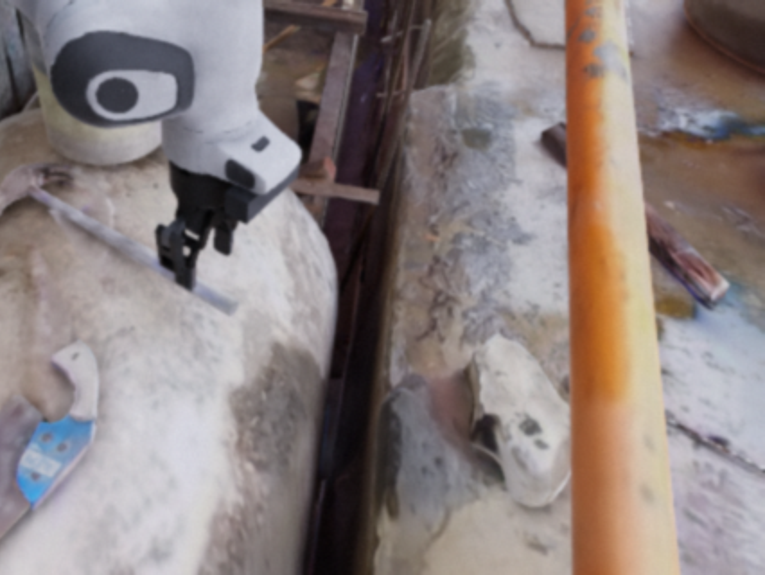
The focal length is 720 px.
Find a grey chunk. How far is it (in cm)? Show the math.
Pixel: (519, 439)
Edges: (470, 359), (565, 482)
Size in pixels = √((565 − 470)² + (482 − 359)²) = 155 px
Physical size ≈ 19.7 cm
Depth = focal length × physical size ÷ size in pixels = 720 × 19.7 ÷ 155 = 91.5 cm
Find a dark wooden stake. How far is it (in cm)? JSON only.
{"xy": [661, 229], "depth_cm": 120.3}
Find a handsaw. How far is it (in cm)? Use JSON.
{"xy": [29, 475], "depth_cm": 65.9}
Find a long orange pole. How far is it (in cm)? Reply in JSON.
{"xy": [634, 423], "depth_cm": 63.3}
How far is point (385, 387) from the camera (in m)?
0.997
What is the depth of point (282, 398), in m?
0.920
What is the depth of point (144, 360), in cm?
81.0
